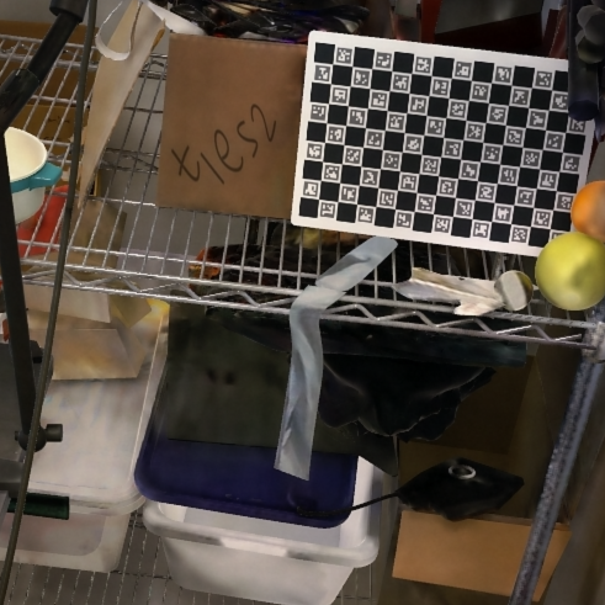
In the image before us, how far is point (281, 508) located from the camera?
5.233 ft

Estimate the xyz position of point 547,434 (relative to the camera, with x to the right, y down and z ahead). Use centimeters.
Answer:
(34.2, 18.4, 177.0)

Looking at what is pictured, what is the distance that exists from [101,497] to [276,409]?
0.266 m

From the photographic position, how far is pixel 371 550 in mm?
1603

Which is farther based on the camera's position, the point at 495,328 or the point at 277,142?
the point at 495,328

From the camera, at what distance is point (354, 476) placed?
164.2 cm

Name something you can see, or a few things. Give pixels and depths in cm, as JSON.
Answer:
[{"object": "translucent strip", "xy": [309, 349], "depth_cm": 131.2}, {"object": "checkerboard calibration board", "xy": [446, 153], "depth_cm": 129.4}, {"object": "pale plastic strip", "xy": [341, 274], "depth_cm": 131.7}]

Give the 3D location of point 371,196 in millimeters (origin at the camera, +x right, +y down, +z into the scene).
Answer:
(72, -110, 1317)

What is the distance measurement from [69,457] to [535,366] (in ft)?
2.298

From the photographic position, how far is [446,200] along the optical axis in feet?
4.291

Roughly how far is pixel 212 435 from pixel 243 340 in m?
0.189

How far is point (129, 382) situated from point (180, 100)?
0.595 metres

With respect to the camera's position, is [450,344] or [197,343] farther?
[197,343]

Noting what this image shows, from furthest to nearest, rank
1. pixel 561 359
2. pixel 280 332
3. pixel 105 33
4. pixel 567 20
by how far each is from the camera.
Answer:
pixel 105 33 → pixel 561 359 → pixel 280 332 → pixel 567 20

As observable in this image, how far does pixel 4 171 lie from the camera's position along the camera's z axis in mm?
827

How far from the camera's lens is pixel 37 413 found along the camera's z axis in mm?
839

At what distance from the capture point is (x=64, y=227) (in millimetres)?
855

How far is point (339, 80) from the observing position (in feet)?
4.218
